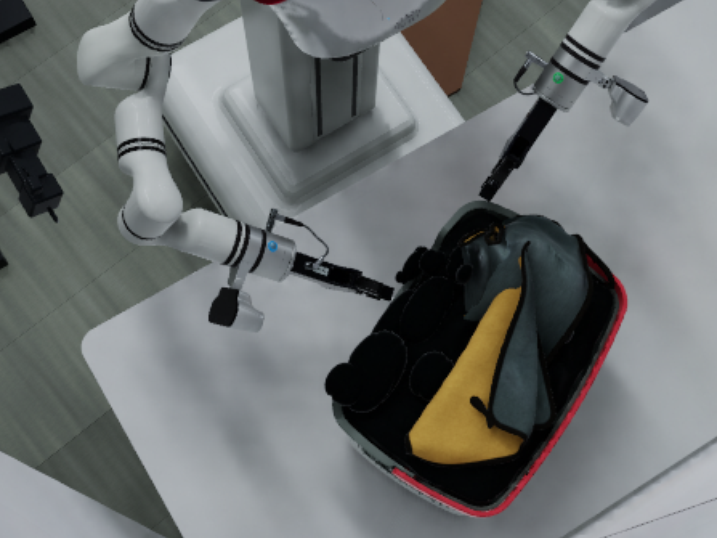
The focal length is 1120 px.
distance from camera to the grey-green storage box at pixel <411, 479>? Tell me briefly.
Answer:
Somewhere near 1.39m.
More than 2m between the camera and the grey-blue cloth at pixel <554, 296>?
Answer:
No
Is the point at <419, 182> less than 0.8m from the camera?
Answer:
No
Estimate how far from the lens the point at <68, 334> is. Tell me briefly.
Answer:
It's about 2.40m away.
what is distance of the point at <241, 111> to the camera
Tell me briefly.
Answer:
I'd say 2.17m.
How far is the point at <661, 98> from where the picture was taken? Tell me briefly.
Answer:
About 1.77m from the camera.
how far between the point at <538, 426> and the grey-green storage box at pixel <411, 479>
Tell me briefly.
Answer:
About 0.17m, straight-line.
